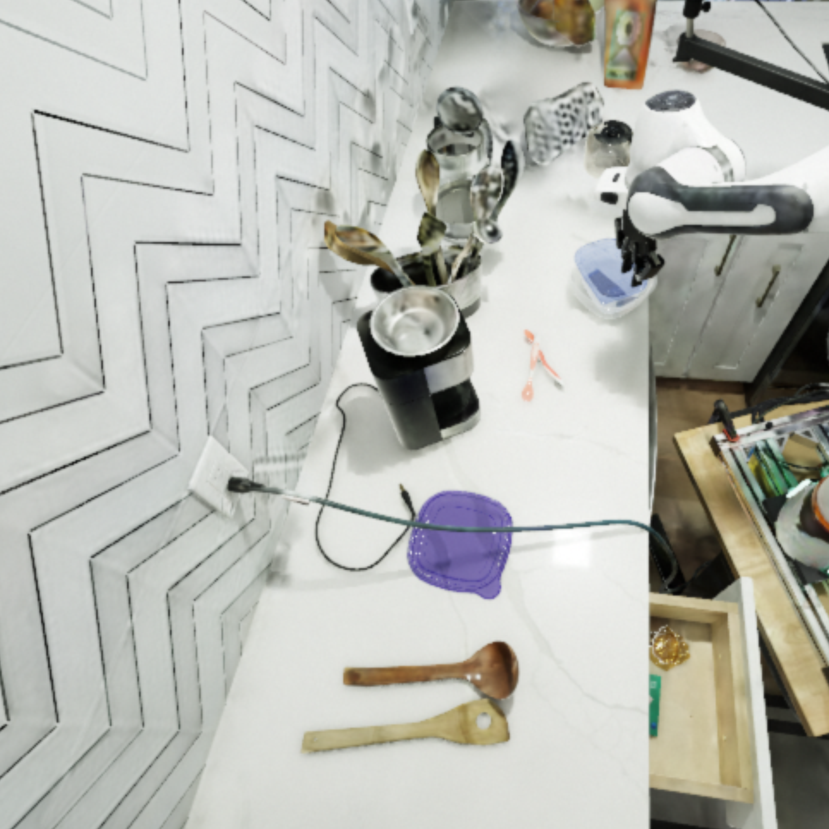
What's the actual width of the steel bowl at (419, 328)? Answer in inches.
My estimate is 5.2 inches.
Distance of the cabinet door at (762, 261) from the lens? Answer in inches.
About 60.9 inches.
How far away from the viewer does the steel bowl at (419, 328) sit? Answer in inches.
Maybe 35.9 inches.
